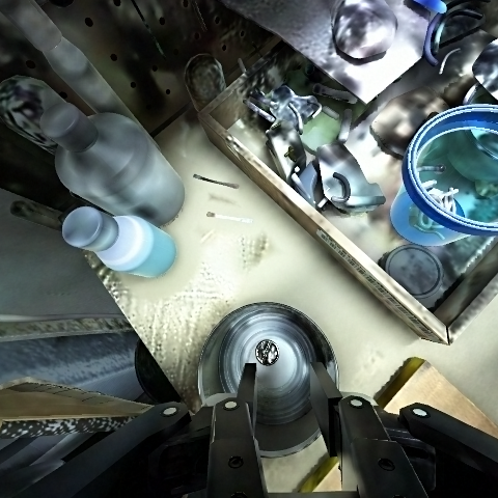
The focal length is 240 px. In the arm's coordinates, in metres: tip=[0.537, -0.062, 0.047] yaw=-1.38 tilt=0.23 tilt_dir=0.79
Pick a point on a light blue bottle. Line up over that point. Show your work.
Light blue bottle: at (156, 245)
Going straight down, the gripper lands at: (287, 361)
Offset right in the picture ≈ -0.090 m
Offset up in the picture ≈ 0.082 m
Picture right, in the arm's axes = (cos(yaw), sin(yaw)) = (cos(-1.38), sin(-1.38)) = (0.190, -0.982)
Picture up, in the arm's axes = (-sin(yaw), cos(yaw)) = (0.982, 0.190)
Move = offset right × picture right + offset up × picture up = -0.090 × (0.190, -0.982) + 0.082 × (0.982, 0.190) = (0.063, 0.104) m
Goal = tip + move = (0.537, -0.062) + (0.063, 0.104) = (0.600, 0.042) m
Distance to move = √(0.063² + 0.104²) = 0.122 m
Lined up before the move (within 0.02 m)? 0.122 ≥ 0.02, so no
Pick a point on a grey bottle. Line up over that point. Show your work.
Grey bottle: at (144, 180)
Going straight down, the gripper lands at: (287, 361)
Offset right in the picture ≈ -0.090 m
Offset up in the picture ≈ 0.121 m
Picture right, in the arm's axes = (cos(yaw), sin(yaw)) = (cos(-1.38), sin(-1.38)) = (0.190, -0.982)
Picture up, in the arm's axes = (-sin(yaw), cos(yaw)) = (0.982, 0.190)
Move = offset right × picture right + offset up × picture up = -0.090 × (0.190, -0.982) + 0.121 × (0.982, 0.190) = (0.102, 0.111) m
Goal = tip + move = (0.537, -0.062) + (0.102, 0.111) = (0.639, 0.049) m
Distance to move = √(0.102² + 0.111²) = 0.151 m
Lined up before the move (within 0.02 m)? 0.151 ≥ 0.02, so no
